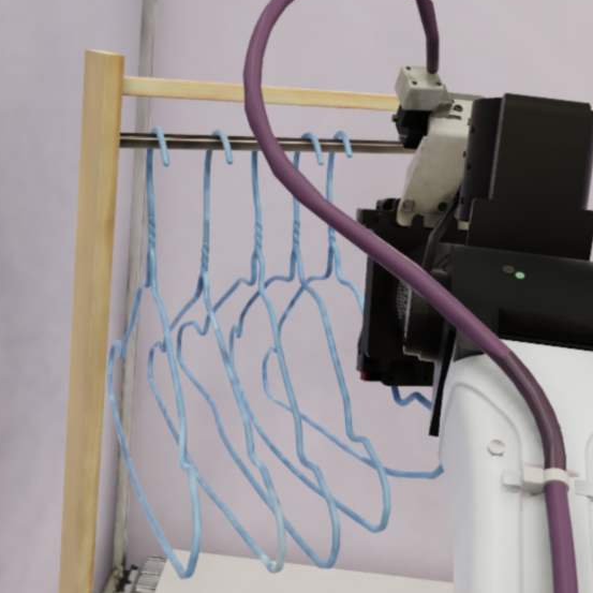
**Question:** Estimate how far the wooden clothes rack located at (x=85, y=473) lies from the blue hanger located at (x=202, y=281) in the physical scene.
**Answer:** 0.142 metres.

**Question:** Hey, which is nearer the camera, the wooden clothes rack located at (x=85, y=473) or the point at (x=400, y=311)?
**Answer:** The point at (x=400, y=311).

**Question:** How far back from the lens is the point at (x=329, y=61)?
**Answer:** 1.029 metres.

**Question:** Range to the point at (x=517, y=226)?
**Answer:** 0.400 metres.

